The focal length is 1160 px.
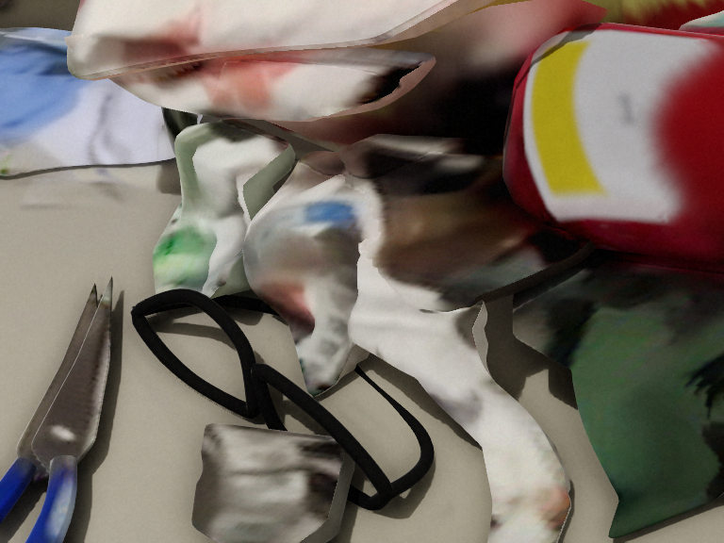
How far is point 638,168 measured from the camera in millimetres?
422

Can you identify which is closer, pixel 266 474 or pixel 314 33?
pixel 266 474

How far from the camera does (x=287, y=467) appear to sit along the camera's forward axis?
1.309 feet

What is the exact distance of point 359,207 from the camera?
0.45 metres

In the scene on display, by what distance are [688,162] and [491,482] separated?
0.14 meters

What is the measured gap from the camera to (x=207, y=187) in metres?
0.46

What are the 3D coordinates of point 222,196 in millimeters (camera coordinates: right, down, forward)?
(-56, -30, 462)

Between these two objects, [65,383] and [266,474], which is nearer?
[266,474]

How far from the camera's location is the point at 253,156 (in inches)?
17.97

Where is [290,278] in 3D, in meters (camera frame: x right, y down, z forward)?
(-0.027, 0.003, 0.447)

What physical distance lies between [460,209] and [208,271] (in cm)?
10.3

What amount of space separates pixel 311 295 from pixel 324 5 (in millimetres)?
110

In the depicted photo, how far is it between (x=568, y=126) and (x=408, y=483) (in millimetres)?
141

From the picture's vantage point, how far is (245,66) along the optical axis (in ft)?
1.46

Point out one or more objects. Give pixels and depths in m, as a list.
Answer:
- blue handled scissors [48,446]: 0.406 m
- brown cloth scrap [427,200]: 0.450 m
- black spectacles [246,356]: 0.421 m

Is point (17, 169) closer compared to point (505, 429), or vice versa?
point (505, 429)

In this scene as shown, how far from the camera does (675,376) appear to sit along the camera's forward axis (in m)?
0.42

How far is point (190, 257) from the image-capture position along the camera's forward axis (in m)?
0.47
